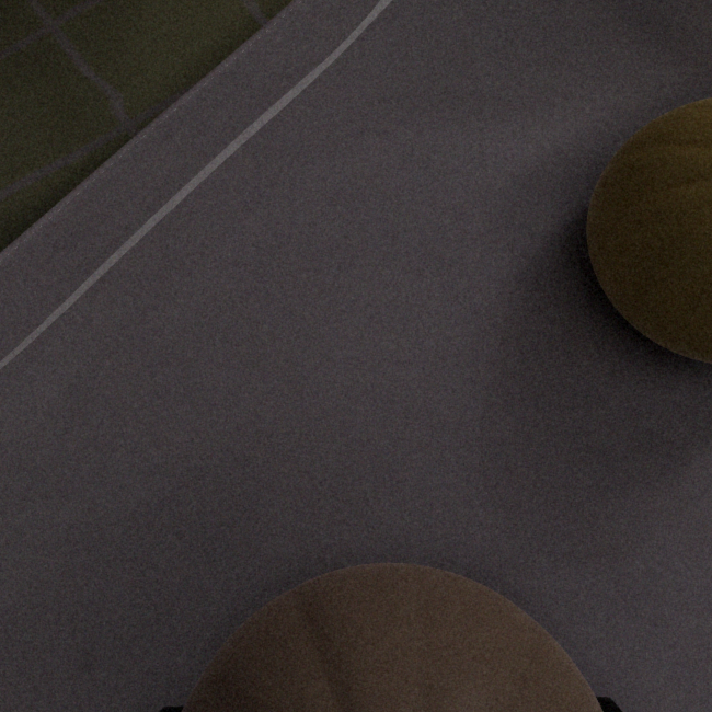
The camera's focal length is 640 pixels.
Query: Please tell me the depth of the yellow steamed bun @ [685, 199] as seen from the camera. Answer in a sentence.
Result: In camera coordinates, the yellow steamed bun @ [685, 199] has a depth of 11.2 centimeters.
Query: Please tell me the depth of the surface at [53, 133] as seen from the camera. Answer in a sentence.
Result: In camera coordinates, the surface at [53, 133] has a depth of 15.9 centimeters.
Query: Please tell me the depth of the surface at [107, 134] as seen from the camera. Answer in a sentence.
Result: In camera coordinates, the surface at [107, 134] has a depth of 15.9 centimeters.
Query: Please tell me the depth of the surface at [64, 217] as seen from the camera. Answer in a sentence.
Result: In camera coordinates, the surface at [64, 217] has a depth of 13.2 centimeters.
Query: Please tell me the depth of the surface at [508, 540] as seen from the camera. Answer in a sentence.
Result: In camera coordinates, the surface at [508, 540] has a depth of 12.8 centimeters.
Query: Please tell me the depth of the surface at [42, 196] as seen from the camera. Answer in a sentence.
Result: In camera coordinates, the surface at [42, 196] has a depth of 15.4 centimeters.
